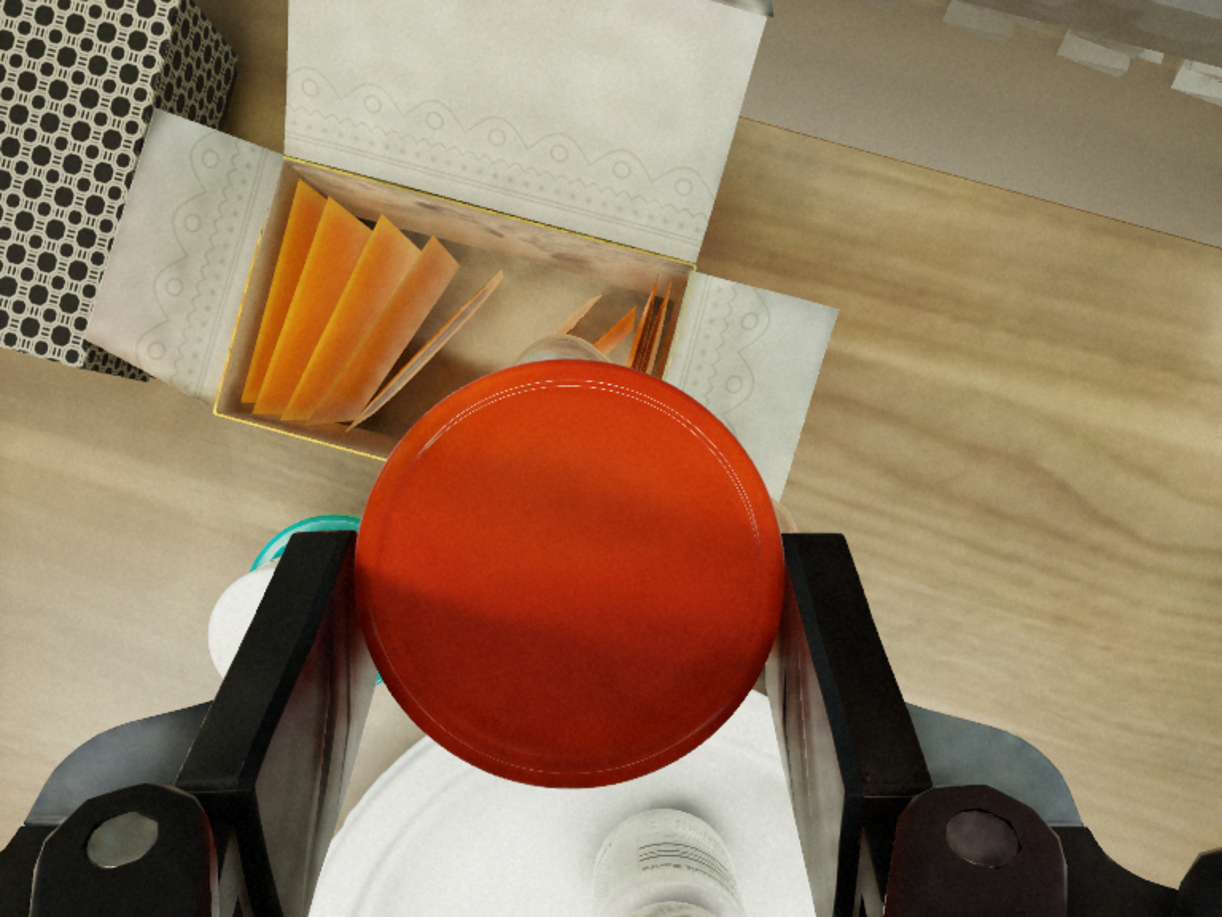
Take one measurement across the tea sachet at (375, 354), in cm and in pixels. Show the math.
Actual size ≈ 6.0 cm
Edges: (329, 423), (447, 249)
Apparent size = √((447 − 329)² + (423 − 249)²) = 210 px
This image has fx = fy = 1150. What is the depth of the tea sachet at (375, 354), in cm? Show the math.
Depth = focal length × actual size ÷ apparent size = 1150 × 6.0 ÷ 210 = 32.9 cm
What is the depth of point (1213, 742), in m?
0.377
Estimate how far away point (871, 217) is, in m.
0.373
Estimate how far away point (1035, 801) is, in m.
0.093
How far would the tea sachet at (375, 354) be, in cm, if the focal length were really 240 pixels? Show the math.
Depth = focal length × actual size ÷ apparent size = 240 × 6.0 ÷ 210 = 6.9 cm
